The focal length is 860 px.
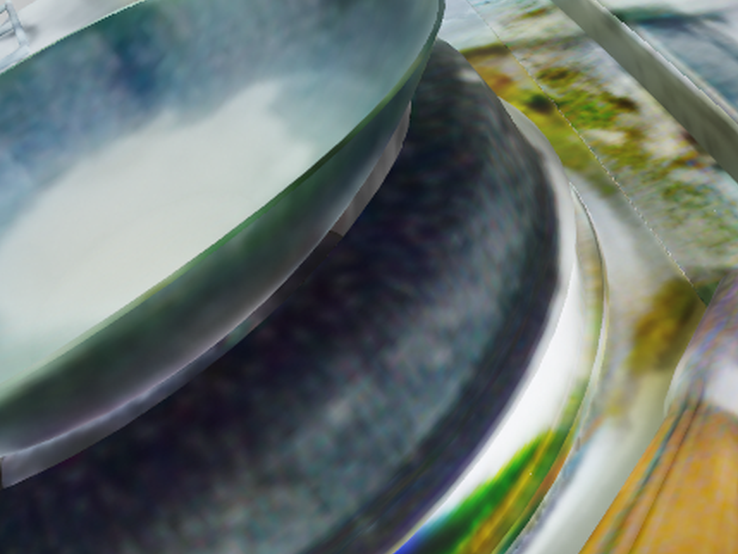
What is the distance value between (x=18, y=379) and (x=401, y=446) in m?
0.138

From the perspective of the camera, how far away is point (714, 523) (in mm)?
246

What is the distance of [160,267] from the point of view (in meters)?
0.497

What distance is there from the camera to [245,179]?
0.531m

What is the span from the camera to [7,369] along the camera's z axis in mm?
474

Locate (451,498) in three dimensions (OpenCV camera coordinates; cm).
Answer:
(3.2, 8.5, 32.3)

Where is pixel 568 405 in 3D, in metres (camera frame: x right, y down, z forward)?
(0.090, 0.057, 0.379)

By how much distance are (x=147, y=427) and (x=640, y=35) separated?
407 mm

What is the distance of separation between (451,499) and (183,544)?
10.6 centimetres

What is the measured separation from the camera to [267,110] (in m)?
0.546

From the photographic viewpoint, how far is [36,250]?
1.835 ft

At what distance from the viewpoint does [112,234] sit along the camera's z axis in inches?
21.93

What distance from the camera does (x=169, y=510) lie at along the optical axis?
273mm

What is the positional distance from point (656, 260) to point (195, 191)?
0.953ft

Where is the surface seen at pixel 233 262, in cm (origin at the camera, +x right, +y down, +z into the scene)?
(-4.4, -0.5, 27.8)

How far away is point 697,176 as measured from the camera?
0.473m
